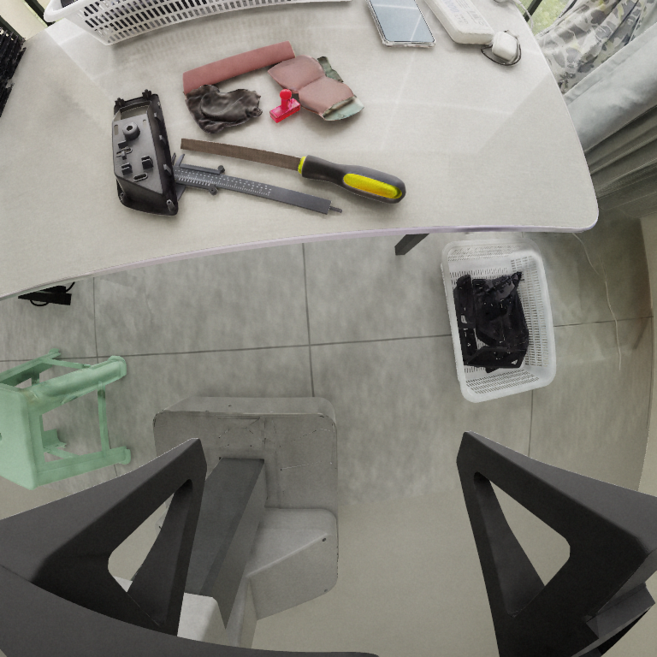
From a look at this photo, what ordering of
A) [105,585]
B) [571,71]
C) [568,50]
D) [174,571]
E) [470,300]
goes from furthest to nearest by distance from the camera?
[470,300] > [571,71] > [568,50] > [174,571] > [105,585]

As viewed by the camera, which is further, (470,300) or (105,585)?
(470,300)

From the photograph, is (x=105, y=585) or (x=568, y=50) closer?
(x=105, y=585)

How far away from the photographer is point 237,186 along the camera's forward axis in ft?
1.113

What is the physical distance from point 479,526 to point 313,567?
798mm

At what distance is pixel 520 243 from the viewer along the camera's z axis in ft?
3.088

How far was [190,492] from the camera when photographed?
93 millimetres

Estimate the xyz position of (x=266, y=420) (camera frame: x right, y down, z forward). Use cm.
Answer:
(-15.5, 23.0, 82.1)

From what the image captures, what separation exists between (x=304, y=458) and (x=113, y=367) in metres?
0.732

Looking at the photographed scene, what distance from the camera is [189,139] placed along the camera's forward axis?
0.331 metres

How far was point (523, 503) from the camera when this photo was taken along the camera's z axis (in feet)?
0.217

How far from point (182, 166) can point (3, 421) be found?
0.878 m

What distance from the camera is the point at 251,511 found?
0.634m

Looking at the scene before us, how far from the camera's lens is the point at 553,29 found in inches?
20.53

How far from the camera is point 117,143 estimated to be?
298 mm

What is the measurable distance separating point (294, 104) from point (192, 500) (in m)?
0.401

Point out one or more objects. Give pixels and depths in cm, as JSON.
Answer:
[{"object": "smartphone", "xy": [388, 20], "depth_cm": 33.1}, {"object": "metal file", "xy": [377, 188], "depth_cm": 31.9}, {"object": "plastic basket", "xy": [457, 266], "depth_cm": 106.9}, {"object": "green plastic stool", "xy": [25, 431], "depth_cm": 60.6}]

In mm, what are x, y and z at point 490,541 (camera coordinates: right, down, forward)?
(48, 62, 79)
